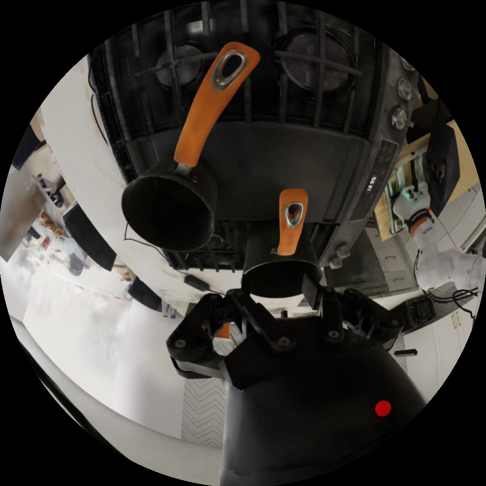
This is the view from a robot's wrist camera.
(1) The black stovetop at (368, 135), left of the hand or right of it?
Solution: right
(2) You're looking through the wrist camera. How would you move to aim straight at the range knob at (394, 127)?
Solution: 28.6 centimetres to the right; 27.3 centimetres up
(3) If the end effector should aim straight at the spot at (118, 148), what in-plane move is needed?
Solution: 30.7 centimetres to the left; 21.9 centimetres up
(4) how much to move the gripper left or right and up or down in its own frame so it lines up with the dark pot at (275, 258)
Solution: 2.2 centimetres to the right; 2.1 centimetres down
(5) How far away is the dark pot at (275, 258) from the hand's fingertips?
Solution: 14.5 centimetres
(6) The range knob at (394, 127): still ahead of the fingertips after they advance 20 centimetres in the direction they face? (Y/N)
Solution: N
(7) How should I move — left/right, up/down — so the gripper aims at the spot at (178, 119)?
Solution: 14.8 centimetres to the left; 23.3 centimetres up
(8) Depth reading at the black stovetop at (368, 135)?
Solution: 21.1 centimetres
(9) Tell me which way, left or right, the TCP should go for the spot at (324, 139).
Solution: right
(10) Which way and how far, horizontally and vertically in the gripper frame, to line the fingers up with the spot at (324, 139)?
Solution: 11.0 centimetres to the right; 20.4 centimetres up
